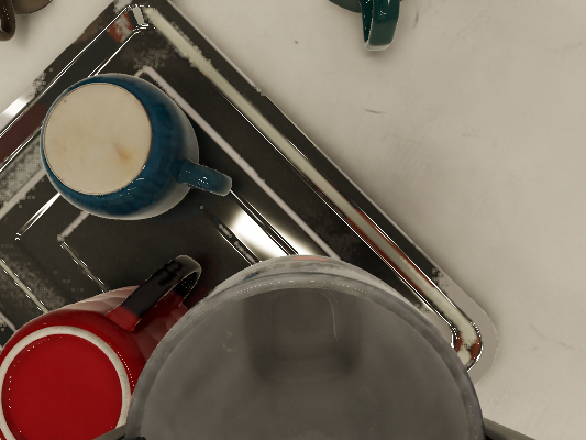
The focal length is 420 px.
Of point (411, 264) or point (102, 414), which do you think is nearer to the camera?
point (102, 414)

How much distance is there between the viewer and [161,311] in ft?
0.856

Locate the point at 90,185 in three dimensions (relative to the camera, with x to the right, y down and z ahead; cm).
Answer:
(-11.1, -1.9, 23.6)

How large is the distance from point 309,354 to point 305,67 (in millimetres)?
206

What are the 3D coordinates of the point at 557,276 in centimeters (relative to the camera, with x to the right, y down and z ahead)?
(17.6, 3.8, 27.8)

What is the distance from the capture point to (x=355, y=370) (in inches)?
6.10

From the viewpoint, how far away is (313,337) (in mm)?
164

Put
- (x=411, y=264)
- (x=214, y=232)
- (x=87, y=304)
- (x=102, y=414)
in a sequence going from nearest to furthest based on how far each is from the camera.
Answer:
(x=102, y=414)
(x=87, y=304)
(x=411, y=264)
(x=214, y=232)

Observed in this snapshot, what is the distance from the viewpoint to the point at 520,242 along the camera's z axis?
11.04 inches

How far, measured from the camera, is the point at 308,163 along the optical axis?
28.1cm

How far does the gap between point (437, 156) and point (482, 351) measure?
0.130m

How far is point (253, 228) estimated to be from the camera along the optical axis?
29.4 centimetres

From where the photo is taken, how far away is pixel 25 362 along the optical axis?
0.214 metres

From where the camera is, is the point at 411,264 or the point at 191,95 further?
the point at 191,95

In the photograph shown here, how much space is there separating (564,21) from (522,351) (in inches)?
8.80

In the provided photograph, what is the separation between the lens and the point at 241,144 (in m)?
0.297

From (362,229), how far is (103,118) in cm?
17.1
